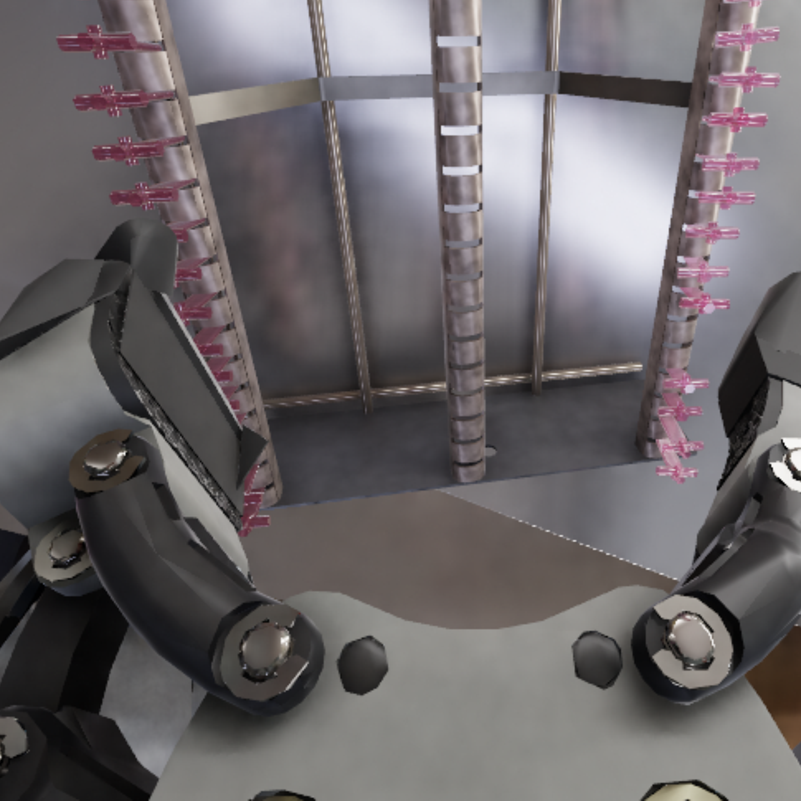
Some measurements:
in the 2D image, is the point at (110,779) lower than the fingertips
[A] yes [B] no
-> [A]
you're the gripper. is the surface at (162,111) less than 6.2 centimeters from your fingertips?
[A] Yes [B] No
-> [B]
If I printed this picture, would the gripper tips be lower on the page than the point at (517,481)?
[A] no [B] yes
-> [A]
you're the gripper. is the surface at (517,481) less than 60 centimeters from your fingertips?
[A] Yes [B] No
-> [A]
